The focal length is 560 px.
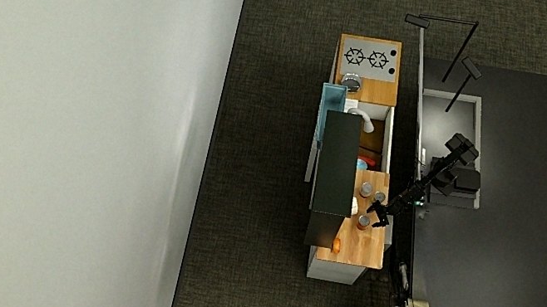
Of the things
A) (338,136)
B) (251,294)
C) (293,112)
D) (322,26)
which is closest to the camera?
(338,136)

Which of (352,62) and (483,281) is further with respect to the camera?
(352,62)

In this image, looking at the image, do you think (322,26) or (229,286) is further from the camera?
(322,26)

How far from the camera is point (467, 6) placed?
3.343 metres

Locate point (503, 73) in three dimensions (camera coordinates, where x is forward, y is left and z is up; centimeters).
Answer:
(253.6, -102.3, 35.7)

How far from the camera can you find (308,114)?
9.915ft

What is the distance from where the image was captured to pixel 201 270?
2665 mm

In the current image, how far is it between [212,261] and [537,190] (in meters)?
1.457

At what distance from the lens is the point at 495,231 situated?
7.338ft

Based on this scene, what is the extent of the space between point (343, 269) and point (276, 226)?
47.3cm

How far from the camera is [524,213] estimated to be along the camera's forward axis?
89.40 inches

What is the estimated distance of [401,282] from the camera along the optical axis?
2.672m

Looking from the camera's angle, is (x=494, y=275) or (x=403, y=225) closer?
(x=494, y=275)

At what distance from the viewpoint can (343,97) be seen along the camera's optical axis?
2249 millimetres

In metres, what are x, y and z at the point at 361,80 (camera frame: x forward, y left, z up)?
(2.429, -0.376, 0.316)

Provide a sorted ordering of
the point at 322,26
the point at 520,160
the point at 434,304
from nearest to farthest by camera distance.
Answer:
the point at 434,304 → the point at 520,160 → the point at 322,26

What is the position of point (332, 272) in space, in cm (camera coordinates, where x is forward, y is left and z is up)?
(249.9, -26.2, -52.7)

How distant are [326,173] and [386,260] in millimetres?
1070

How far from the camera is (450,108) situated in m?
2.414

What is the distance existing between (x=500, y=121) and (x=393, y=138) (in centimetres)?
64.1

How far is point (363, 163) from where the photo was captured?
7.978 ft

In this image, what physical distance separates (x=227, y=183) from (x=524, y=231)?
137.2cm

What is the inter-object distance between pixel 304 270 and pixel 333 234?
75.5cm
